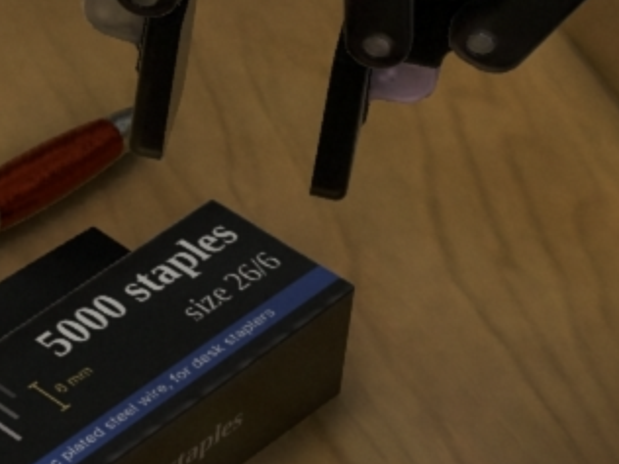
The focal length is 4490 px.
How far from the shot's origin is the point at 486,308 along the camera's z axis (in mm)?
967

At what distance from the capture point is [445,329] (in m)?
0.960

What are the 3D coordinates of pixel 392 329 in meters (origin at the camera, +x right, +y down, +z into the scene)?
(0.018, 0.021, 0.959)

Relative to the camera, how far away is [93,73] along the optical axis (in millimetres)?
1015

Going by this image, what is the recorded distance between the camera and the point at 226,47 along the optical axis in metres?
1.027

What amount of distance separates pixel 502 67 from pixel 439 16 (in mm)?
14

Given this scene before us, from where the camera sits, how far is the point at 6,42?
102.1cm

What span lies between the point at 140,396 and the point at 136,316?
24 millimetres

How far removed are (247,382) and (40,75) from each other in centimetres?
13.6

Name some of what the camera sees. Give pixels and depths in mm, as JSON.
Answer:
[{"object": "black box", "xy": [32, 425], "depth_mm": 880}]

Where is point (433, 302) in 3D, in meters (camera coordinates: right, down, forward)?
(0.027, 0.015, 0.967)

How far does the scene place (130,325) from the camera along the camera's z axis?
2.967 ft

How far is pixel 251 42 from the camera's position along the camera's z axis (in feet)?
3.376

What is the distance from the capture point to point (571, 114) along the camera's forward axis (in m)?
1.020

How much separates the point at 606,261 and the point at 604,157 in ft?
0.117
